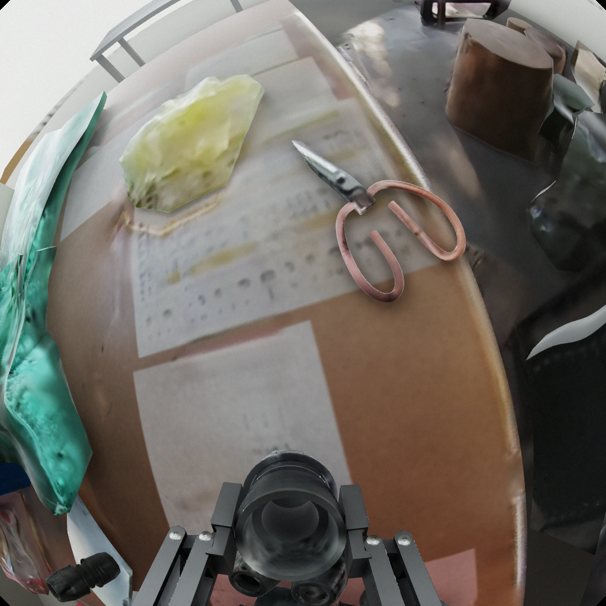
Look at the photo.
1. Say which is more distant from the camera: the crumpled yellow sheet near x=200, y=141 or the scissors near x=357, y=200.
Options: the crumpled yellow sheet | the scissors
the crumpled yellow sheet
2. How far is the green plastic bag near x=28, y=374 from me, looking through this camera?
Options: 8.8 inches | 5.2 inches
8.8 inches
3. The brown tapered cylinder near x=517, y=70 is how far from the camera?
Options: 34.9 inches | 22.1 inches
22.1 inches
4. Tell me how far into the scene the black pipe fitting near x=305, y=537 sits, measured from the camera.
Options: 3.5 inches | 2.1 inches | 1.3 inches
3.5 inches
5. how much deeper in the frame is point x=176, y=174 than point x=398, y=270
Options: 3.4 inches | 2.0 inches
3.4 inches
